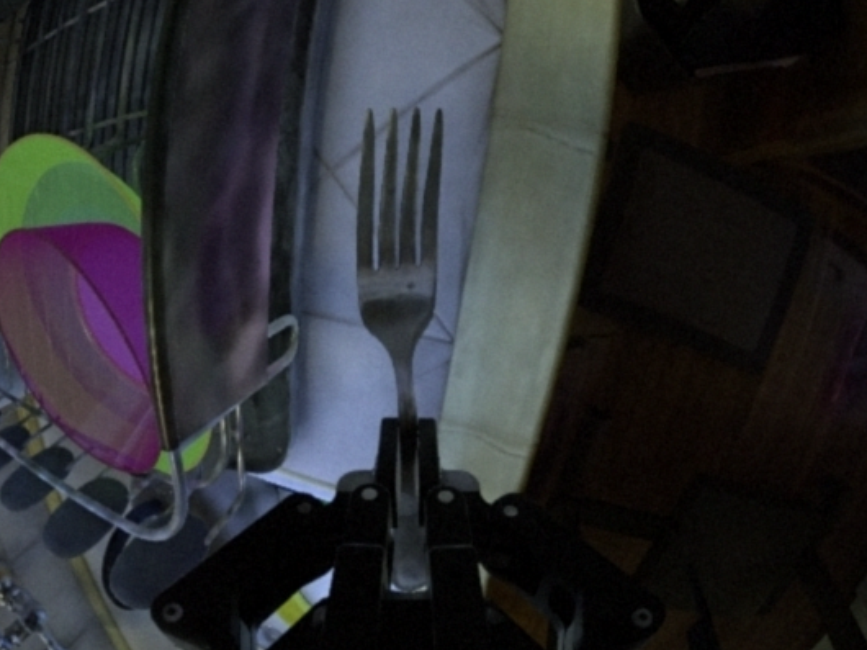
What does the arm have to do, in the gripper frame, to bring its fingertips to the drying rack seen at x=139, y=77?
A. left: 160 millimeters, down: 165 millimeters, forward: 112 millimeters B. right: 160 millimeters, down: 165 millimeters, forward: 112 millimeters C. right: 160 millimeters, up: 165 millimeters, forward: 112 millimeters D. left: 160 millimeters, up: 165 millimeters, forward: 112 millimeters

D

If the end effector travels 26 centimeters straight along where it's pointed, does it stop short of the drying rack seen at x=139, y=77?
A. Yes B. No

B

